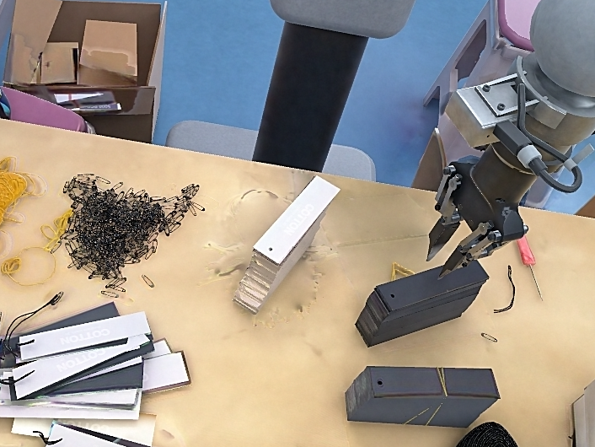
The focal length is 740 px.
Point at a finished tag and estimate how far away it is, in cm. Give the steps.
Location: (107, 358)
Opposite edges: (15, 385), (146, 337)
Size in the image = sqrt((146 - 15)^2 + (385 - 337)^2) = 140 px
Real size ≈ 13.5 cm
Depth = focal length * real size / size in the image = 740 * 13.5 / 140 = 71.4 cm
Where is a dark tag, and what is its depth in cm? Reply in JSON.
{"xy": [425, 284], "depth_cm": 77.3}
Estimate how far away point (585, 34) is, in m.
0.491
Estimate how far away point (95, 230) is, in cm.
83.4
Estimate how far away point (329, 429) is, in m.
0.741
